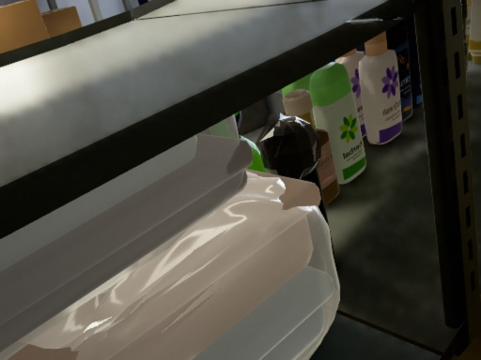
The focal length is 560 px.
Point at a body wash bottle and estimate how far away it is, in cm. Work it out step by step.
Pixel: (379, 68)
Endpoints: (376, 44), (384, 143)
Size in the image = √((384 - 376)² + (143 - 44)²) = 99 px
Actual size ≈ 13.7 cm
Distance = focal length × actual size / size in the image = 560 × 13.7 / 99 = 77.5 cm
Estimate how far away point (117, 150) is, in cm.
22.6
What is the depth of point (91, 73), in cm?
32.0
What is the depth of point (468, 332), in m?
0.460
